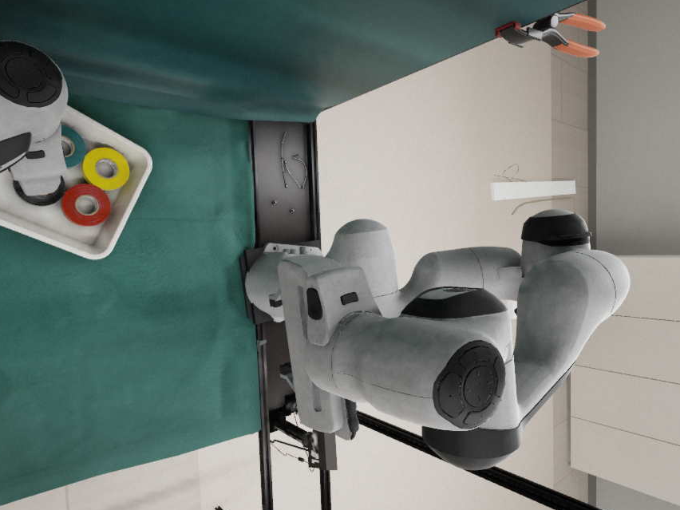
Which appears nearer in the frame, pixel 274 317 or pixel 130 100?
pixel 130 100

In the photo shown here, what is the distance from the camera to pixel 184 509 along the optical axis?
1653 mm

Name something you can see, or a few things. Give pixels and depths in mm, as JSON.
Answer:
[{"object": "yellow tape", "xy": [110, 183], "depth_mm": 826}, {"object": "green tape", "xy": [78, 144], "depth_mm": 797}, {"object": "red tape", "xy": [66, 200], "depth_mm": 784}]

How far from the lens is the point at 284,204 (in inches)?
42.52

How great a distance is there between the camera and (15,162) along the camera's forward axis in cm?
55.9

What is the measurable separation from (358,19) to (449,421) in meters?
0.566

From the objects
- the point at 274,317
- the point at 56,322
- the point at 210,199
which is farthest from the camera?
the point at 274,317

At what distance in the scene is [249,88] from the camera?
0.908 m

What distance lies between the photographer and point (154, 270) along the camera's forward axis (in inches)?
35.13

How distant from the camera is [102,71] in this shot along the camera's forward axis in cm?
79.5

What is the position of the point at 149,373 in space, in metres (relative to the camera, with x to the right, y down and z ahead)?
(-0.377, 0.236, 0.884)

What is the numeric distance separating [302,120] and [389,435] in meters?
0.754

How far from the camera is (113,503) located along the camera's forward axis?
4.942 feet

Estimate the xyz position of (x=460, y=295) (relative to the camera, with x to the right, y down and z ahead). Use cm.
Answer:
(11.2, 3.8, 40.3)

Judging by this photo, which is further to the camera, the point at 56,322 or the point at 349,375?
the point at 56,322

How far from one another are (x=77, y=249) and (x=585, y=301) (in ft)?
2.599

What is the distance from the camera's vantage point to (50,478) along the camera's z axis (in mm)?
781

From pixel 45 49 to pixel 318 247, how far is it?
63.7 cm
